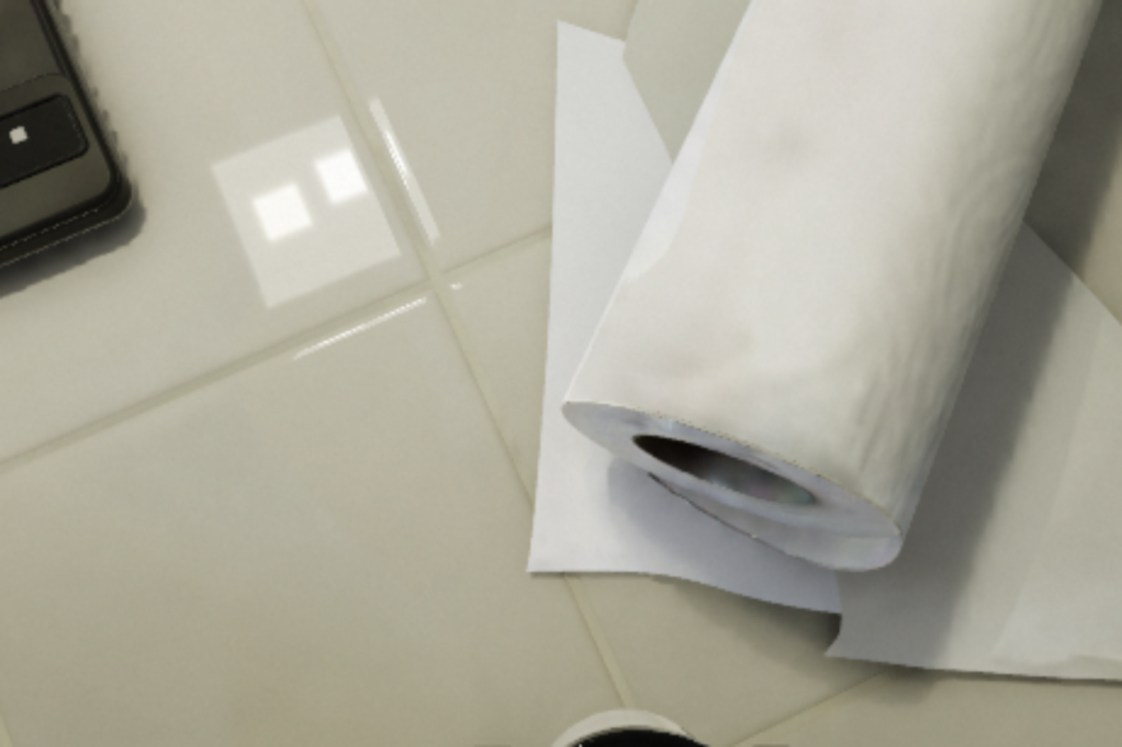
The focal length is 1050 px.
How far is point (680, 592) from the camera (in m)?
0.29
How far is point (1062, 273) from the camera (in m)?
0.30
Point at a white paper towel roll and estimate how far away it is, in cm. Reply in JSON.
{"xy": [909, 130], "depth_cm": 22.6}
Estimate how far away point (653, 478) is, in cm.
28.7
